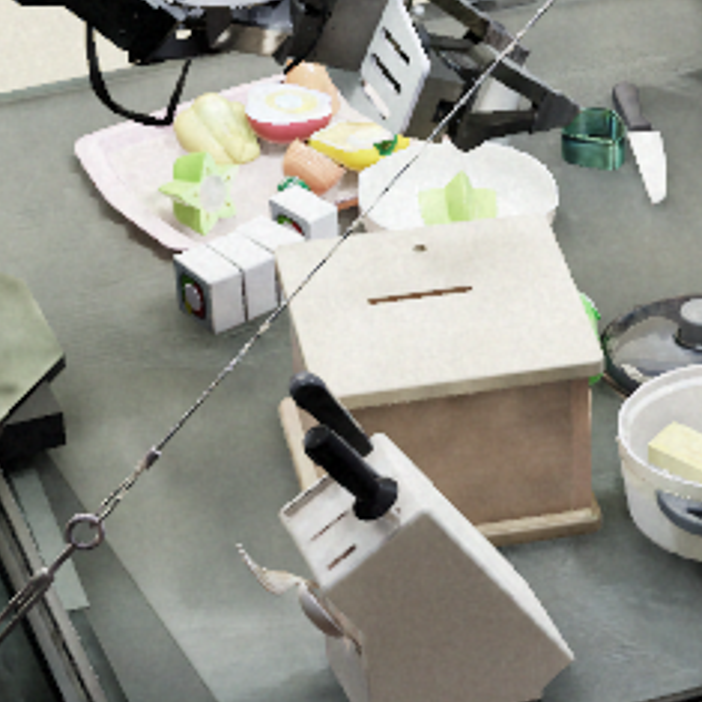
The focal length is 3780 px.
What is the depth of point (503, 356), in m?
1.932
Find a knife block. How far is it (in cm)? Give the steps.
Location: (422, 643)
Edge pixels: (325, 654), (489, 545)
Apparent size = sqrt((489 - 325)^2 + (654 - 545)^2) = 197 px
Actual size ≈ 10.0 cm
Depth = focal length * actual size / apparent size = 3780 * 10.0 / 197 = 191.9 cm
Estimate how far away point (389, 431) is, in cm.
193.5
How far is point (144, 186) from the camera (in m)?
2.281
